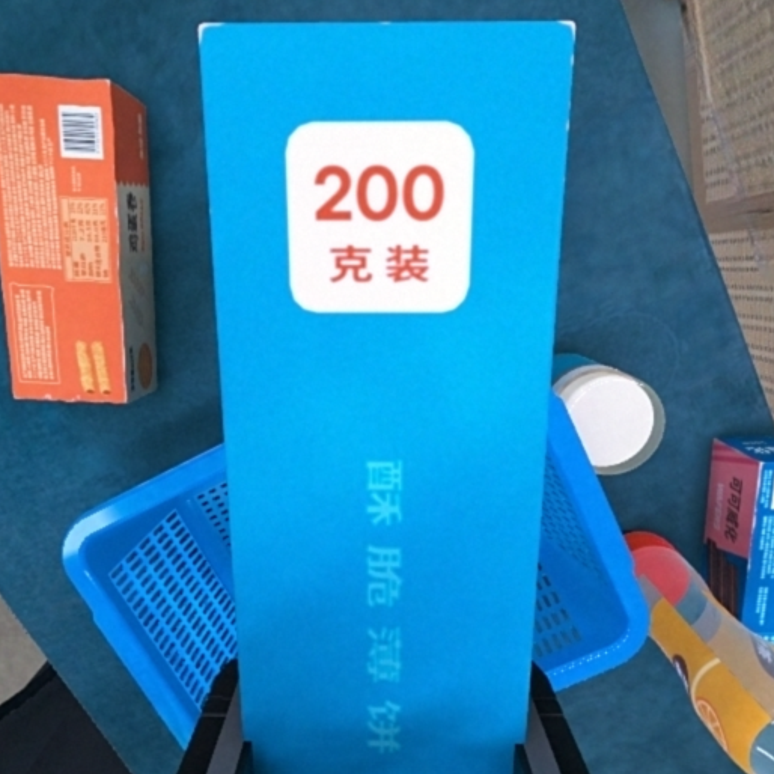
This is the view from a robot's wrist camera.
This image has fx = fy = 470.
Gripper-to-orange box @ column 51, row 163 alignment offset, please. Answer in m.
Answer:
left 0.224 m; up 0.173 m
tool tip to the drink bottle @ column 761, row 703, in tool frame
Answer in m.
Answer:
right 0.221 m; down 0.144 m; forward 0.128 m
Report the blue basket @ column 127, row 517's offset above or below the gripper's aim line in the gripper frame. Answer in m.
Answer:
down 0.062 m
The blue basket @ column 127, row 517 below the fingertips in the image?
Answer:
no
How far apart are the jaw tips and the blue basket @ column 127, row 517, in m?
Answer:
0.260 m
